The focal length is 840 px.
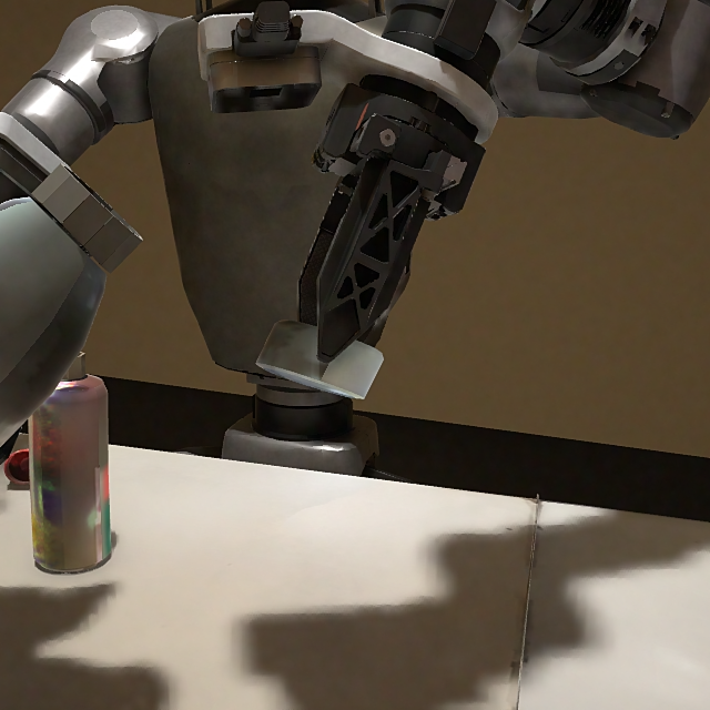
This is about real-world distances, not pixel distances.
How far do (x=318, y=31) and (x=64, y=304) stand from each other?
137 millimetres

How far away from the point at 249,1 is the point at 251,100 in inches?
13.89

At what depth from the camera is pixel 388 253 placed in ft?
1.01

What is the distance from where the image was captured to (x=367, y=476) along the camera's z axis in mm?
768

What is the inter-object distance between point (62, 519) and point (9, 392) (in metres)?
0.20

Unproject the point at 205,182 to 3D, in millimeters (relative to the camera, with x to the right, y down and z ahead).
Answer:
(-116, -134, 654)

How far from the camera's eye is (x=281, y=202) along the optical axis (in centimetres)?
63.8

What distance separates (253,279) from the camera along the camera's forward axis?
679 mm

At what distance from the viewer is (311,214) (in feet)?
2.09

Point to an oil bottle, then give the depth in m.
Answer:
(54, 439), 0.466 m

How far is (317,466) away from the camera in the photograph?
0.73m

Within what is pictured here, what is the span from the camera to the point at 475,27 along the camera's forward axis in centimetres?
31.0

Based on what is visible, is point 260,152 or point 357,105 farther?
point 260,152

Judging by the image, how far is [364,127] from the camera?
309mm

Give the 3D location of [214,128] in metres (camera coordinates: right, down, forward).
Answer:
(-0.106, -0.172, 0.635)

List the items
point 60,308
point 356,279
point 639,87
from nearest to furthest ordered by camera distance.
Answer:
point 60,308 < point 356,279 < point 639,87

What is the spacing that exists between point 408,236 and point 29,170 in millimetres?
163

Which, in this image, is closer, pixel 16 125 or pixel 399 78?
pixel 399 78
